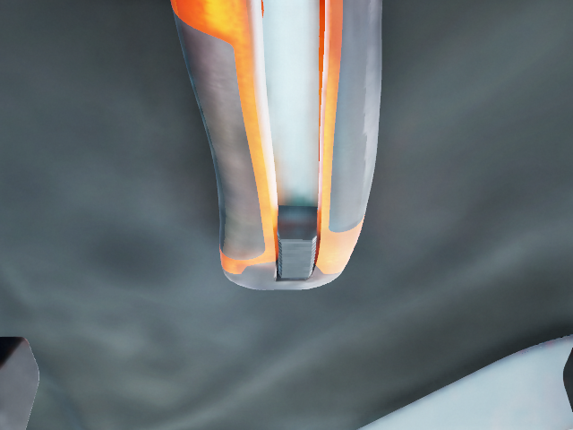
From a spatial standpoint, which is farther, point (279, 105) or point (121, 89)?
point (121, 89)

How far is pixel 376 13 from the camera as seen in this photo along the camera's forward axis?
9.2 cm

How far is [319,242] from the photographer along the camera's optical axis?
159mm

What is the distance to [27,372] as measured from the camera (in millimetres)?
98

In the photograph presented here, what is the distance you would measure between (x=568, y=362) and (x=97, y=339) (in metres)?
0.20

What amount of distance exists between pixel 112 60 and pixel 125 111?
0.02m

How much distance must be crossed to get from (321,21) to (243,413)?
0.861ft

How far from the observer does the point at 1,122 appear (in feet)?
0.54

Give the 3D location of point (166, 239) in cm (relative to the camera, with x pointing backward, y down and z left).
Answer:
(-20.3, 0.8, 3.9)

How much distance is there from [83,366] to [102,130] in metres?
0.15

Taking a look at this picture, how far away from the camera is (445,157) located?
0.17 m

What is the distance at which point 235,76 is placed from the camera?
3.91 inches

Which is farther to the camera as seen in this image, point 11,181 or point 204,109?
point 11,181

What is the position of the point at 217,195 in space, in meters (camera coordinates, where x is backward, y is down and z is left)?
(-0.186, -0.006, 0.021)

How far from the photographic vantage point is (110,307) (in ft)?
0.78

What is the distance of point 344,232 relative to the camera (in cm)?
15.4

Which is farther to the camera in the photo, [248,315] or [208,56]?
[248,315]
